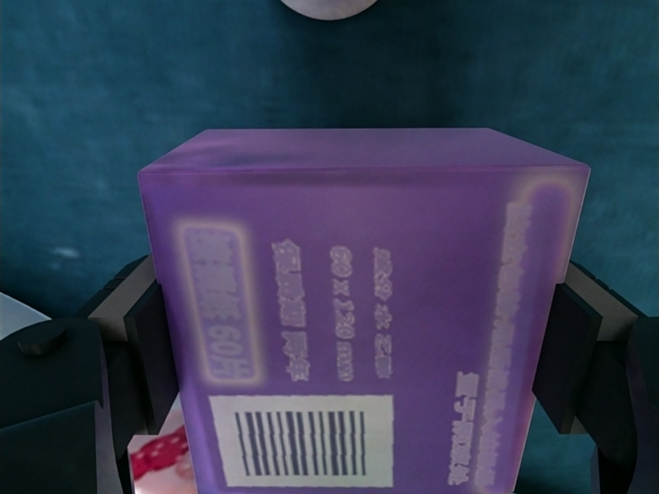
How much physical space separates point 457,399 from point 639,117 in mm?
130

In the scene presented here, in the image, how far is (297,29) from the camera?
0.135 metres

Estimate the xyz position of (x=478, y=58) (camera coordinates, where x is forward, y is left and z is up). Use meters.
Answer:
(0.139, -0.048, 0.062)

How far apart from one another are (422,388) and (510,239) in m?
0.031

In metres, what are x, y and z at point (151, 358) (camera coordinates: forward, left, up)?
(0.066, 0.027, -0.017)

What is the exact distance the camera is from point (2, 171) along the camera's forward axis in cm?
15.0

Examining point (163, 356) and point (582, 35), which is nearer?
point (163, 356)

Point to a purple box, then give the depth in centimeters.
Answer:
(357, 248), 6.7 centimeters

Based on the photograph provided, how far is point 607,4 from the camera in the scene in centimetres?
13.4

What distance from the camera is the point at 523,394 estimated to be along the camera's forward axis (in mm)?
79

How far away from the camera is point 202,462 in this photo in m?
0.085

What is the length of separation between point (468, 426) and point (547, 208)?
44mm

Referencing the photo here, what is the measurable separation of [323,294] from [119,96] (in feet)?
0.376

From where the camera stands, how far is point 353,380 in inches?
3.04

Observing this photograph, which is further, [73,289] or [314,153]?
[73,289]

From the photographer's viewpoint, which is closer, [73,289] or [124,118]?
[124,118]

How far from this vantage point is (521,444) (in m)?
0.083

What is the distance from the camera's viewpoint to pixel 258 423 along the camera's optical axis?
0.266ft
